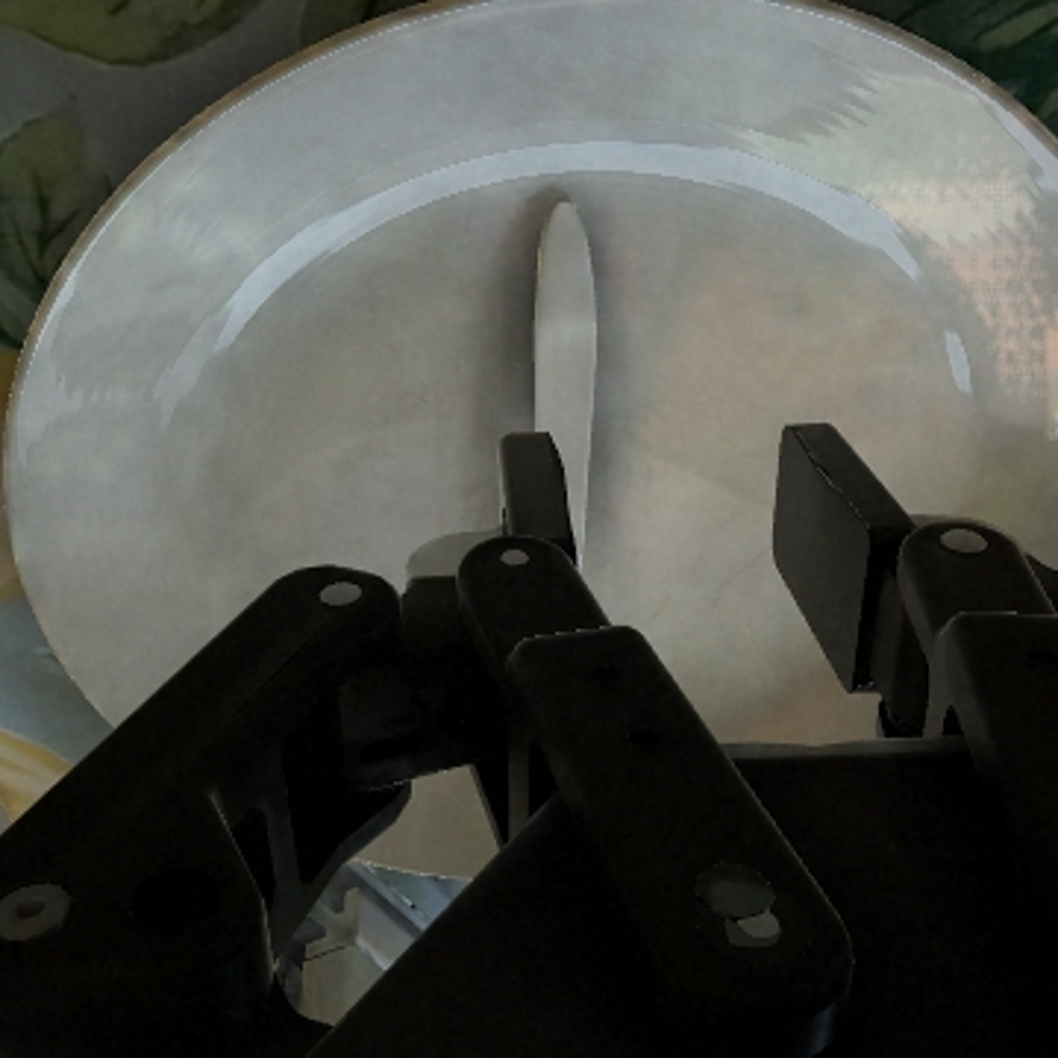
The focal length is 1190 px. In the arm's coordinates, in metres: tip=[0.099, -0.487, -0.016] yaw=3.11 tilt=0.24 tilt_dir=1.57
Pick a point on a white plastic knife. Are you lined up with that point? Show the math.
White plastic knife: pixel (571, 398)
Where the gripper would land: (606, 283)
Offset right in the image ≈ -0.006 m
Offset up in the image ≈ -0.019 m
Image right, in the arm's axes = (cos(yaw), sin(yaw)) = (cos(3.11), sin(3.11)) = (-1.000, 0.032)
Image up, in the arm's axes = (-sin(yaw), cos(yaw)) = (-0.032, -1.000)
Move = offset right × image right + offset up × image up = -0.006 × (-1.000, 0.032) + (-0.019) × (-0.032, -1.000) = (0.007, 0.019) m
New position = tip + move = (0.099, -0.487) + (0.007, 0.019) = (0.106, -0.468) m
Length of the move = √(0.007² + 0.019²) = 0.02025 m
Lined up (within 0.02 m)? 0.02025 ≥ 0.02, so no
